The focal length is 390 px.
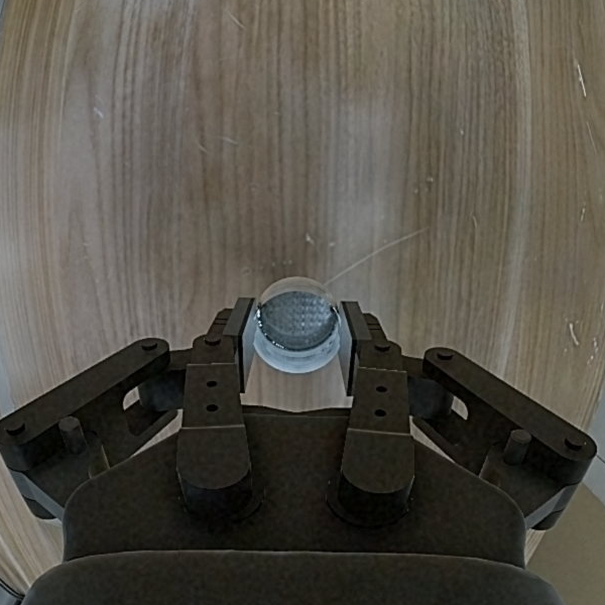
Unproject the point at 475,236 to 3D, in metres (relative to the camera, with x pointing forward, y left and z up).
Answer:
(0.204, -0.099, 0.036)

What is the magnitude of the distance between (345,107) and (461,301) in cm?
12.8

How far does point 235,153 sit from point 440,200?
11.3 centimetres

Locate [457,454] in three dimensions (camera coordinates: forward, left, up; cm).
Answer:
(9.7, -4.2, -4.3)

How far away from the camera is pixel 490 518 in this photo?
5.5 centimetres

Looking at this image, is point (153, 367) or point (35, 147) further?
point (35, 147)

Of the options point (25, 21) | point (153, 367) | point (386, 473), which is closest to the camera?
point (386, 473)

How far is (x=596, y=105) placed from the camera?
181 mm

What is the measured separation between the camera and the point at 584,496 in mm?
1004

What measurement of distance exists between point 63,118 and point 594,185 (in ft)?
1.10

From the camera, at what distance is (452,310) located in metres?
0.22

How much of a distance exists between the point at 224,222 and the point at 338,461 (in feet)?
0.51

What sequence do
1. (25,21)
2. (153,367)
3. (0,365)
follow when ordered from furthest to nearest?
(0,365)
(25,21)
(153,367)

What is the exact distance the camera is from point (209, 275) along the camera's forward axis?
0.677 feet

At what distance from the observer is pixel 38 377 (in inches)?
8.81

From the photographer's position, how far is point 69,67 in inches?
6.67

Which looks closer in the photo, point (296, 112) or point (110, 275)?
point (296, 112)

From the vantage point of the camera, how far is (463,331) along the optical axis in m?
0.22

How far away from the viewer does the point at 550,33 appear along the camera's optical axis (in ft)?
0.55

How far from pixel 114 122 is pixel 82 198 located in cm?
4.7

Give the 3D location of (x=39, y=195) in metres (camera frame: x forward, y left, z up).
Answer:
(0.190, 0.159, 0.059)

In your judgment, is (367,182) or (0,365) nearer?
(367,182)

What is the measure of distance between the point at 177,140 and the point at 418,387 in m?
0.17
